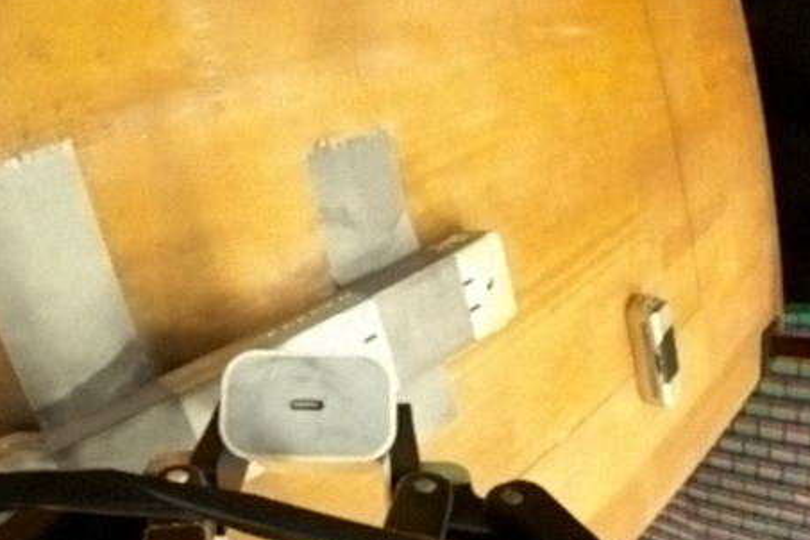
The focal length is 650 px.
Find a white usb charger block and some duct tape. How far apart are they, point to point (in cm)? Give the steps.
White usb charger block: pixel (258, 421), depth ≈ 14.7 cm
Duct tape: pixel (67, 285), depth ≈ 20.8 cm
Gap across the image ≈ 8.2 cm
Depth gap = 20.8 - 14.7 = 6.1 cm
Distance = √(gap across the image² + depth gap²) = √(8.2² + 6.1²) = 10.2 cm
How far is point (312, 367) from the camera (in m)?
0.153
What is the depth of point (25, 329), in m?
0.199
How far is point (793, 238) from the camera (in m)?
0.629
